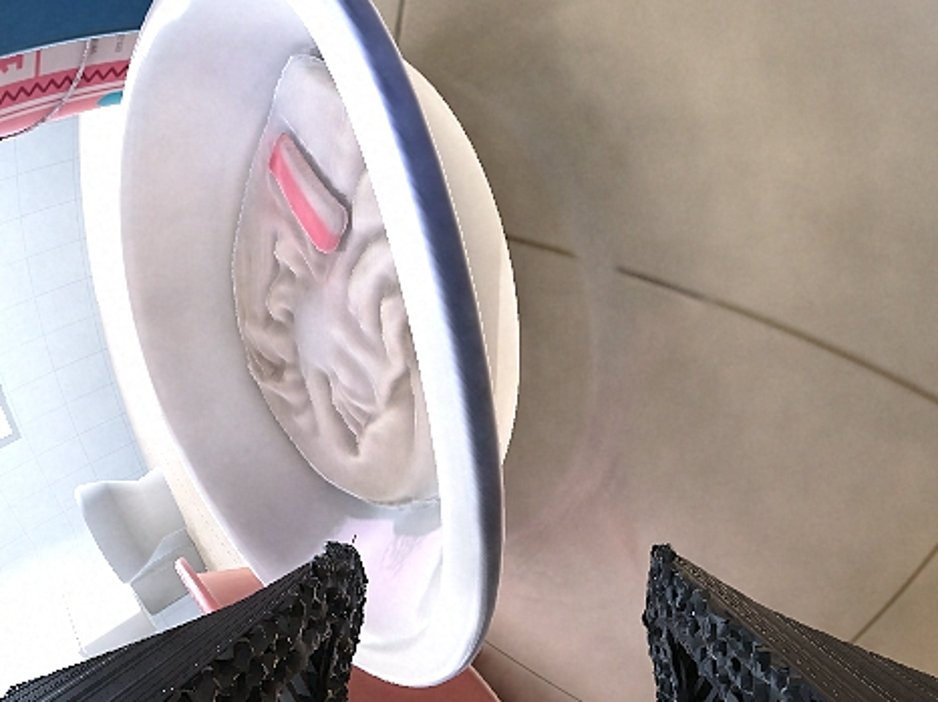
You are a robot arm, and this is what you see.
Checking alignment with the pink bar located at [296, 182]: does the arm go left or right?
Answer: left
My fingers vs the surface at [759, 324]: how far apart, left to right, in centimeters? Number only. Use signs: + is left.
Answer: -8.8
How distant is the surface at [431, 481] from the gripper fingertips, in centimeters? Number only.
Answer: 14.2
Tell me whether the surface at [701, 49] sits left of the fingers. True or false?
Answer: False.
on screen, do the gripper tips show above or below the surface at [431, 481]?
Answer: Below.
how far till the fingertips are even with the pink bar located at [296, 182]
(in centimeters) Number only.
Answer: 16.4
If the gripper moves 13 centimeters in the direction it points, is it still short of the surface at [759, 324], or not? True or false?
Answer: False.
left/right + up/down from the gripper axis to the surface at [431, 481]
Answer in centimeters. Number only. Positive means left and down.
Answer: 3.9, 5.5
